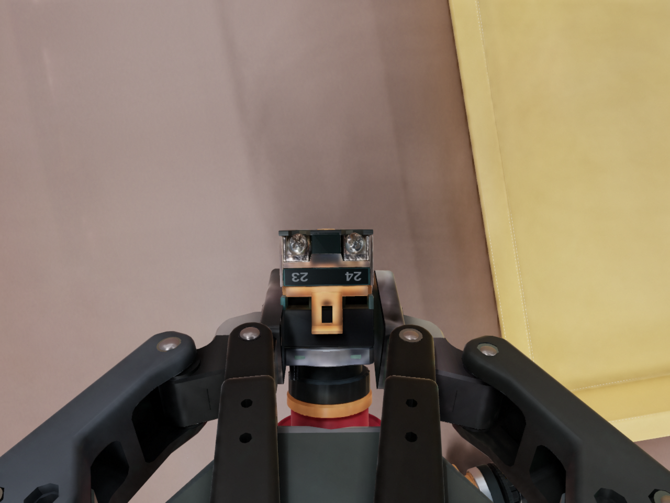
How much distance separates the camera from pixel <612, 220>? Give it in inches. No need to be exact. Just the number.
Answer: 11
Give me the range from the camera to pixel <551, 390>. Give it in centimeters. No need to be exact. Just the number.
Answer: 11
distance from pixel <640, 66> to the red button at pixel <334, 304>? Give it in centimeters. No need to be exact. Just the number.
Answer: 26
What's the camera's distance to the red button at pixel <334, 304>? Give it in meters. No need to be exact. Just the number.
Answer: 0.14
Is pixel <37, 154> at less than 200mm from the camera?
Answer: no
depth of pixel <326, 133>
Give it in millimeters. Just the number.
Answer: 288
